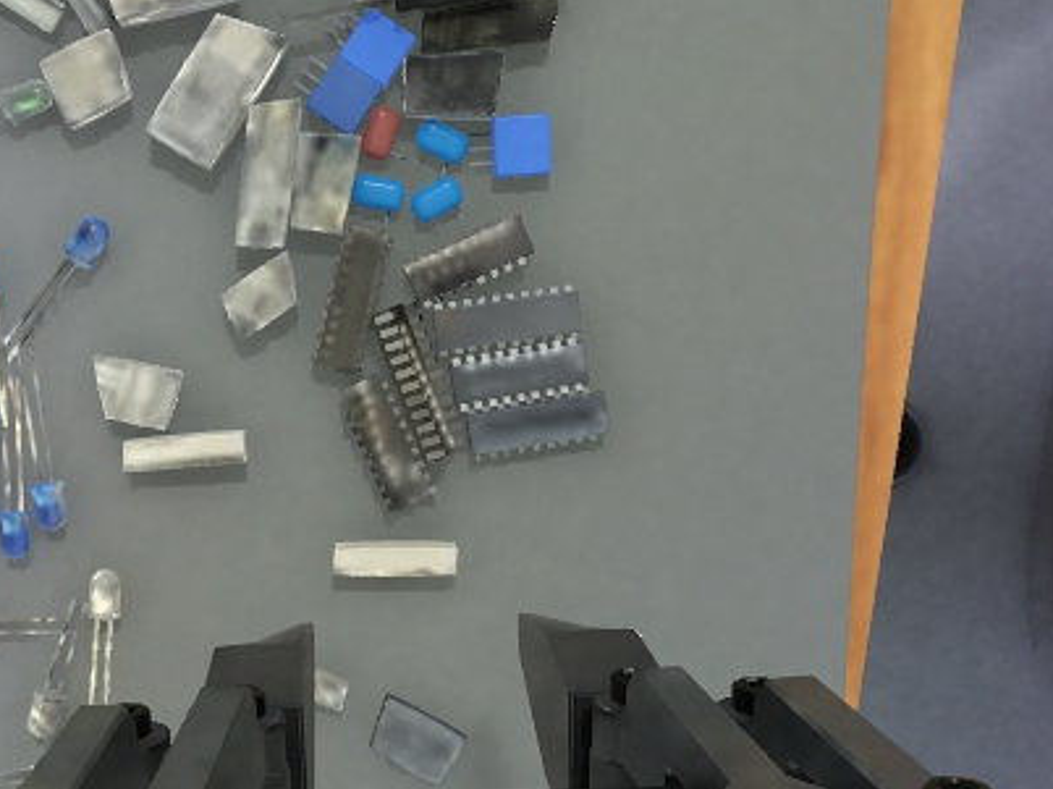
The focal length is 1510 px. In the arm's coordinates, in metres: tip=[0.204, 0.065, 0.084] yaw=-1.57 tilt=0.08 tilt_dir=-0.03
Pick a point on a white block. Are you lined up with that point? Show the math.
White block: pixel (388, 554)
Spot straight below the gripper: (405, 582)
Error right in the image ~ -0.003 m
Error up in the image ~ 0.006 m
Image right, in the arm's axes = (cos(yaw), sin(yaw)) = (cos(-1.57), sin(-1.57)) = (0.001, -1.000)
Image up, in the arm's axes = (-sin(yaw), cos(yaw)) = (1.000, 0.001)
Move = error right * image right + error up * image up = -0.003 * (0.001, -1.000) + 0.006 * (1.000, 0.001) = (0.006, 0.003) m
New position = tip + move = (0.204, 0.065) + (0.006, 0.003) = (0.210, 0.068) m
Length of the move = sqrt(0.006**2 + 0.003**2) = 0.007 m
Lined up (within 0.02 m)? 0.007 < 0.02, so yes
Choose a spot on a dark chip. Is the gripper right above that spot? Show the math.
Dark chip: pixel (472, 266)
Spot straight below the gripper: (405, 582)
Error right in the image ~ 0.014 m
Error up in the image ~ 0.056 m
Image right, in the arm's axes = (cos(yaw), sin(yaw)) = (cos(-1.57), sin(-1.57)) = (0.001, -1.000)
Image up, in the arm's axes = (-sin(yaw), cos(yaw)) = (1.000, 0.001)
Move = error right * image right + error up * image up = 0.014 * (0.001, -1.000) + 0.056 * (1.000, 0.001) = (0.056, -0.014) m
New position = tip + move = (0.204, 0.065) + (0.056, -0.014) = (0.260, 0.051) m
Length of the move = sqrt(0.056**2 + (-0.014)**2) = 0.058 m
Lined up (within 0.02 m)? 0.058 >= 0.02, so no
